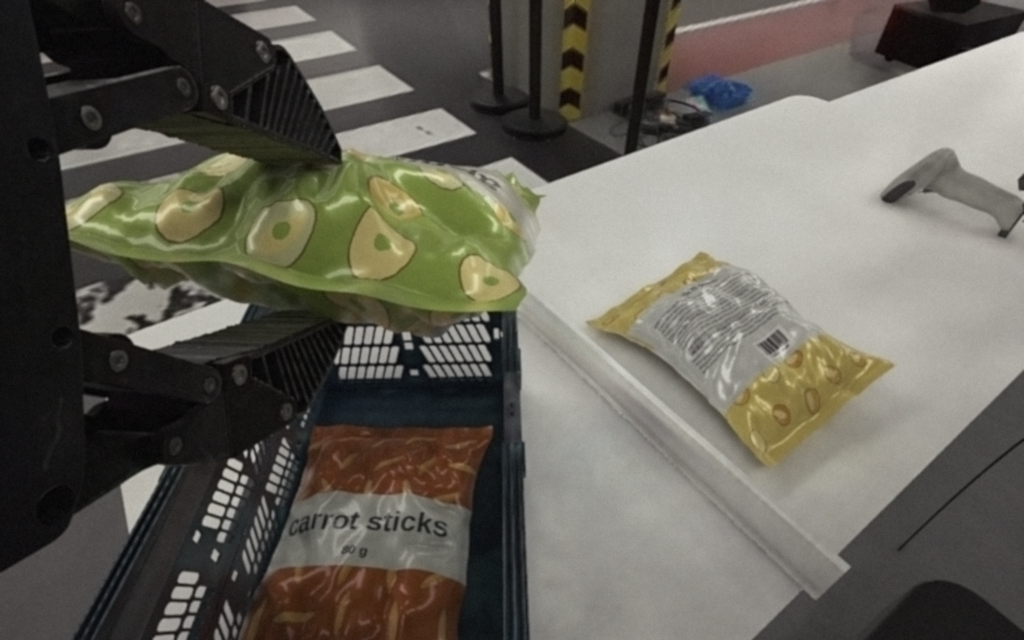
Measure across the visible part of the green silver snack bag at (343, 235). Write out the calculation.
Actual size ~ 13.8 cm
Endpoints: (80, 197), (528, 263)
Size in pixels = sqrt((528 - 80)**2 + (263 - 197)**2) = 453 px
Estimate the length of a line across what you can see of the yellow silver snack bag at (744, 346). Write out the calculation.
Actual size ~ 21.3 cm
Endpoints: (660, 280), (832, 415)
Size in pixels = sqrt((832 - 660)**2 + (415 - 280)**2) = 219 px
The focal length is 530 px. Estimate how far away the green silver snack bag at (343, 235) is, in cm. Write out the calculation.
Depth = focal length * actual size / size in pixels = 530 * 13.8 / 453 = 16.1 cm
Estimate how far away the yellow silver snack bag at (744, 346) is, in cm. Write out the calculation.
Depth = focal length * actual size / size in pixels = 530 * 21.3 / 219 = 51.5 cm
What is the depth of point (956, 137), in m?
1.056
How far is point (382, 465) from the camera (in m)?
0.415
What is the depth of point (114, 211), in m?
0.158
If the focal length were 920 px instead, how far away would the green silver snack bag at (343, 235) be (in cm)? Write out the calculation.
Depth = focal length * actual size / size in pixels = 920 * 13.8 / 453 = 28.0 cm
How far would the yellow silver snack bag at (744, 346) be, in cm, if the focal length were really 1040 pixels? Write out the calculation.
Depth = focal length * actual size / size in pixels = 1040 * 21.3 / 219 = 101.2 cm
